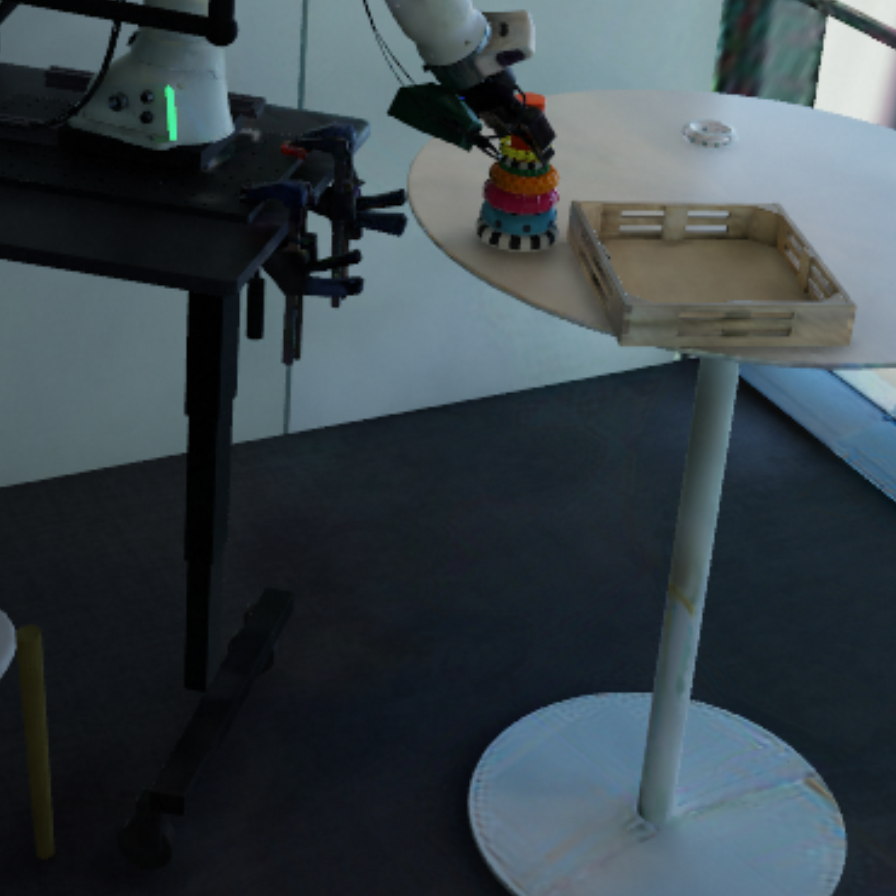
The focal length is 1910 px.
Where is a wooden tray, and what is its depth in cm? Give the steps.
Location: (751, 291)
Edge pixels: (584, 273), (833, 273)
Apparent size = 833 - 584 = 249 px
Physical size ≈ 30.2 cm
Distance from the camera = focal length × physical size / apparent size = 1910 × 30.2 / 249 = 231.7 cm
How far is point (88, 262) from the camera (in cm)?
236.5
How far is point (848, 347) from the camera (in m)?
2.26
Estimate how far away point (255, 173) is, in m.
2.64
